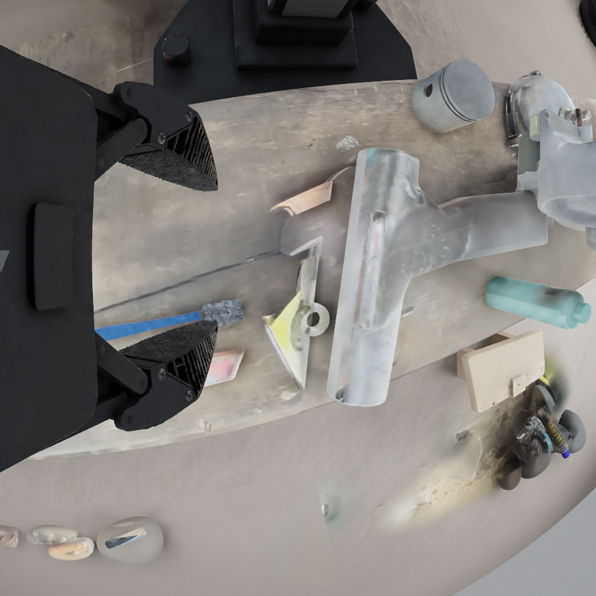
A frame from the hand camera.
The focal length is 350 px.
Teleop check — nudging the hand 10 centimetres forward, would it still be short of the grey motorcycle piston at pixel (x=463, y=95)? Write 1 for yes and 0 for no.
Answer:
0
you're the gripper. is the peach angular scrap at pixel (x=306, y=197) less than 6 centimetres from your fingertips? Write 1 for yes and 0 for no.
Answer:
0
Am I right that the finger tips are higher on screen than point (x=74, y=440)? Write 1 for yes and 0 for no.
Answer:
1.
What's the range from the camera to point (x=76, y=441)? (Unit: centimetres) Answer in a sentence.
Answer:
Point (x=76, y=441) has a depth from the camera of 22.8 centimetres.
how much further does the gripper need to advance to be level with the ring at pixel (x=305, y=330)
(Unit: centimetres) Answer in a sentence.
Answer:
The axial distance from the jaws to the ring at pixel (x=305, y=330) is 8.9 centimetres.
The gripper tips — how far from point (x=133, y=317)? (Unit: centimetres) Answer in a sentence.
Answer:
The separation between the fingertips and point (x=133, y=317) measures 11.1 centimetres.
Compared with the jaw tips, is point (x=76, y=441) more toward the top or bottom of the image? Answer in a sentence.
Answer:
Point (x=76, y=441) is nearer the bottom of the image than the jaw tips.
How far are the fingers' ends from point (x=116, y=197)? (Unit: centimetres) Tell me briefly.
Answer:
Straight-line range from the fingertips to point (x=116, y=197): 11.5 centimetres.
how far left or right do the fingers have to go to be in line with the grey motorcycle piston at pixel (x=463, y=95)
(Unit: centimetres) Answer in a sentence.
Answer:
With respect to the gripper tips, the lateral displacement of the grey motorcycle piston at pixel (x=463, y=95) is 16.9 centimetres to the right.
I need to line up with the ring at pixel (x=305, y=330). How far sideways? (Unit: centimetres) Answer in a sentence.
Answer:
I need to move sideways to line up with the ring at pixel (x=305, y=330), and the move is 3.5 centimetres to the right.
